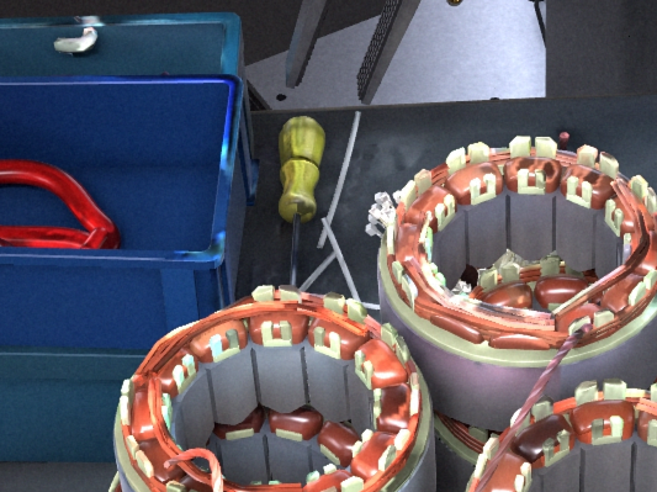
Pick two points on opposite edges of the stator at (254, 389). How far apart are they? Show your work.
True size ~ 11.5 cm
Opposite edges: (122, 389), (428, 389)
Size in pixels = 428 - 122 = 306 px
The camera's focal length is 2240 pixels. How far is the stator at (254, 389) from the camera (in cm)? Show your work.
Distance = focal length * true size / size in pixels = 2240 * 11.5 / 306 = 84.2 cm
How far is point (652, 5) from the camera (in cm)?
184.5
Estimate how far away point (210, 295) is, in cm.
109.0
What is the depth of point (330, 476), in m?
0.808
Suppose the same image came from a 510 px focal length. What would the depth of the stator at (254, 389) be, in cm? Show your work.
Distance = focal length * true size / size in pixels = 510 * 11.5 / 306 = 19.2 cm
